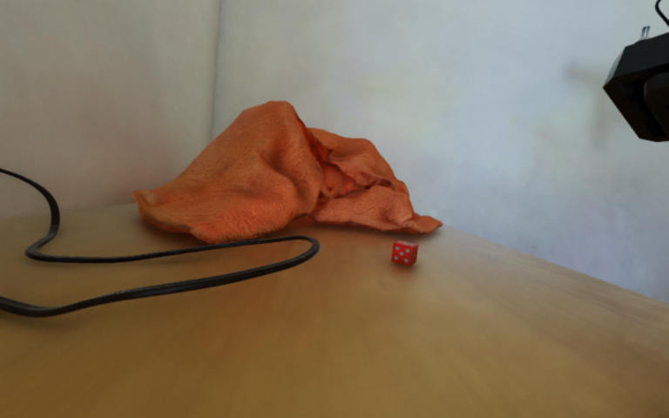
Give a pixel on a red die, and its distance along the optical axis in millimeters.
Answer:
(404, 257), 196 millimeters

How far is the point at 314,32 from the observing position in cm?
58.8

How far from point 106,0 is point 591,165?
966 mm

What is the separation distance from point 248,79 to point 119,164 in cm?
35.9

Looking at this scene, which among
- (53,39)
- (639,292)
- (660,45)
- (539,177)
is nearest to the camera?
(660,45)

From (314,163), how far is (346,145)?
11.6cm

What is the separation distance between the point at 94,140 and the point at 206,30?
36.5 centimetres

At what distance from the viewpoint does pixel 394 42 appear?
598 millimetres

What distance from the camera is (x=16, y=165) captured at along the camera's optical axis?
0.22 meters

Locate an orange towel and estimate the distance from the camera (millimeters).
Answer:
[284, 157], 300 millimeters

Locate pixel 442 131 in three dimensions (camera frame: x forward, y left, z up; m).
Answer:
(0.624, -0.259, 0.186)

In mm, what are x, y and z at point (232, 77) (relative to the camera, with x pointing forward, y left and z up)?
(591, 231, 298)

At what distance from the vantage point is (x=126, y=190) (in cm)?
35.3

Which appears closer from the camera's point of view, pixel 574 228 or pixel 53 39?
pixel 53 39

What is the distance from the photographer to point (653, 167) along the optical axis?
0.66 metres

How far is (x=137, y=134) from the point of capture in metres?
0.36

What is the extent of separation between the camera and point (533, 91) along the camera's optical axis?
0.62 metres

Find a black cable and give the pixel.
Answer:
(33, 312)

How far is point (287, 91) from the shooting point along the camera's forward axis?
0.60 metres

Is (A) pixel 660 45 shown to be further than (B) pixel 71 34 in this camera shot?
No
